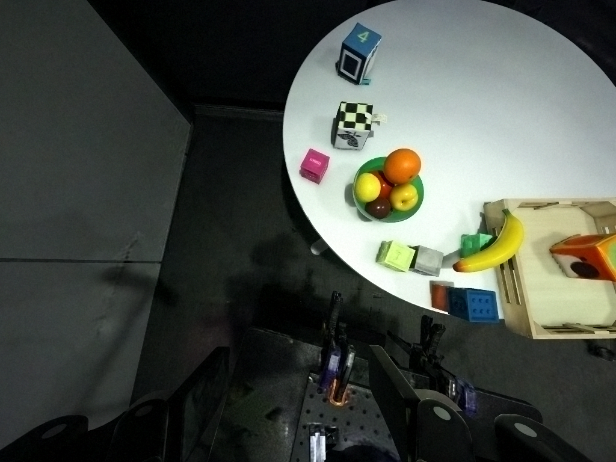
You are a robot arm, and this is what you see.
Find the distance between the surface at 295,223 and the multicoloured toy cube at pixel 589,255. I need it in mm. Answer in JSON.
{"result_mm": 1082}
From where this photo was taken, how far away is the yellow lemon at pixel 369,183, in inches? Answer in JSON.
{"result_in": 14.6}
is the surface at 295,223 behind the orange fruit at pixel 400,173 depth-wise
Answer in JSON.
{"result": true}
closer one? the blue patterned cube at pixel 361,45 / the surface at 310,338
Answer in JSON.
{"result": "blue patterned cube at pixel 361,45"}
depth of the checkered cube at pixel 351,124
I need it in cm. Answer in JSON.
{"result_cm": 43.2}
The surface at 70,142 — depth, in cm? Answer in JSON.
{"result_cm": 69.4}
